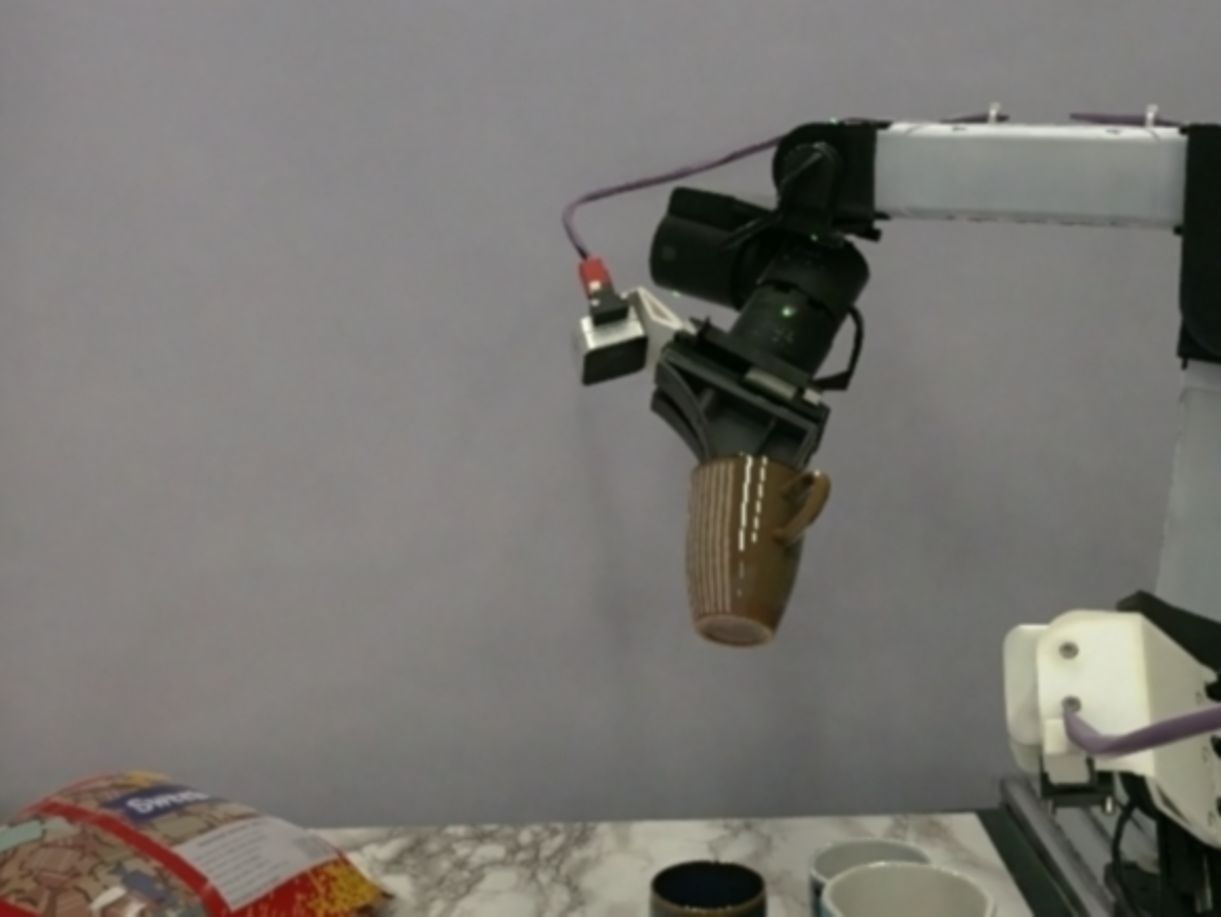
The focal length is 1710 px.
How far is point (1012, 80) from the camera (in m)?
1.228
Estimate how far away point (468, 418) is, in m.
1.214
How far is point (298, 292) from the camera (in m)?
1.192
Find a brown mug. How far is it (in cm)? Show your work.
Position in the image: (724, 561)
Edge pixels: (719, 643), (766, 457)
Span in pixels = sqrt((766 - 719)^2 + (643 - 457)^2) = 192 px
Real span: about 10.0 cm
Depth = focal length * real span / span in pixels = 1710 * 10.0 / 192 = 89.1 cm
